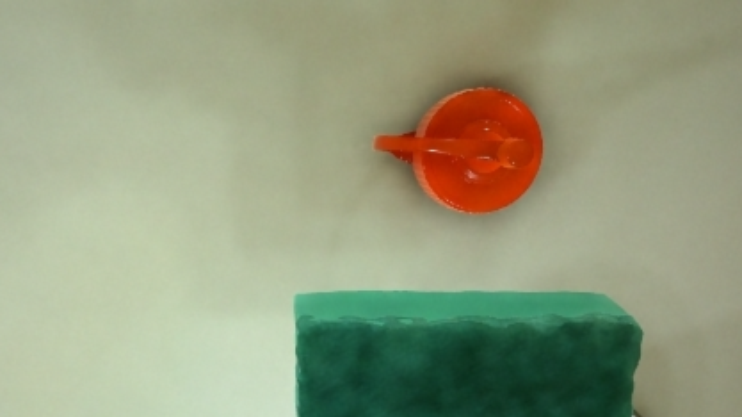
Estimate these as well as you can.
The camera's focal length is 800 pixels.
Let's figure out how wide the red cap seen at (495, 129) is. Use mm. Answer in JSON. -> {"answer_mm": 43}
